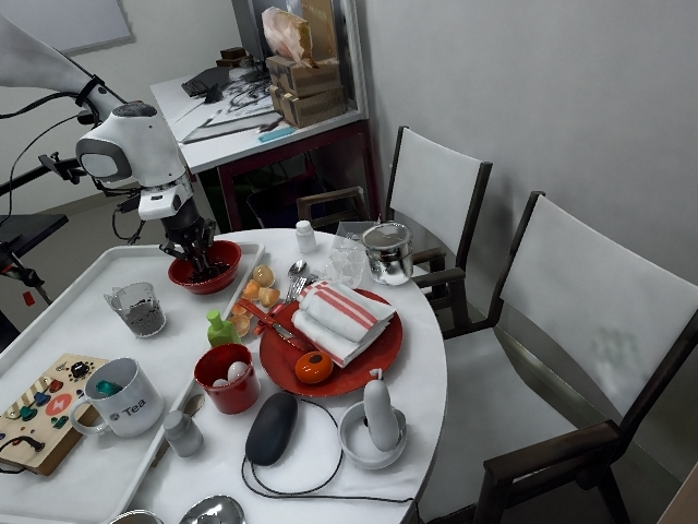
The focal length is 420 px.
What distance is the casserole at pixel column 400, row 249 from the camera at?
(A) 0.828 m
(B) 0.488 m
Answer: A
If I'm looking through this camera, how far away is the white printed mug at pixel column 135, row 413?
(A) 0.339 m
(B) 0.176 m
(C) 0.091 m
(D) 0.653 m
Answer: D
What is the direct line distance between the white chair at pixel column 590, row 311 and the light grey rounded cylinder at pixel column 386, row 426?
(A) 0.594 m
(B) 1.163 m
(C) 0.154 m
(D) 0.303 m
Answer: A
how far away is the white chair at pixel column 590, row 311 from the camera in this shot
(A) 0.904 m
(B) 0.489 m
Answer: A
In this picture, how far from the camera is pixel column 615, row 198?
(A) 0.264 m
(B) 0.959 m
(C) 1.826 m
(D) 0.504 m
Answer: B
At what distance from the camera does the light grey rounded cylinder at pixel column 386, row 426 appear?
(A) 0.118 m
(B) 1.197 m
(C) 0.256 m
(D) 0.553 m
Answer: D
i need the depth for the clear jug at pixel column 121, row 305
(A) 0.853 m
(B) 1.363 m
(C) 3.477 m
(D) 2.177 m
Answer: A
Depth comparison between pixel column 436, row 46 and pixel column 590, row 285: which is farther?
(A) pixel column 590, row 285
(B) pixel column 436, row 46
Answer: B
